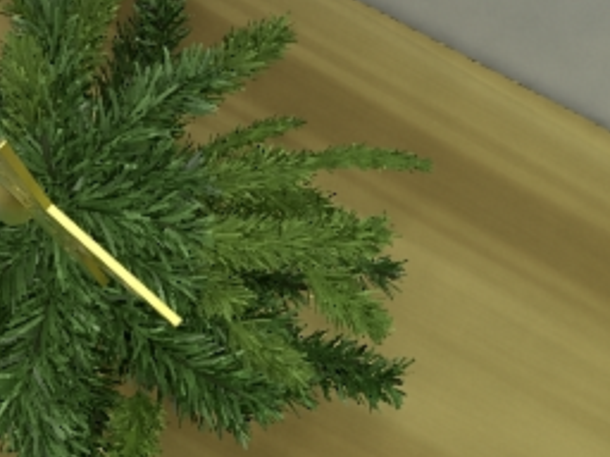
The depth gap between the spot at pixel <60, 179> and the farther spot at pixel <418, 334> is 341 millimetres.
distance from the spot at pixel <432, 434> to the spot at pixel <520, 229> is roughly 135 millimetres
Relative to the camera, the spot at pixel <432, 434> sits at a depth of 1029 millimetres.
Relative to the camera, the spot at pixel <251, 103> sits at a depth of 1033 millimetres.
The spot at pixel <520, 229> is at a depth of 1049 millimetres.
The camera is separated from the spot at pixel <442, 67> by 1052 millimetres.
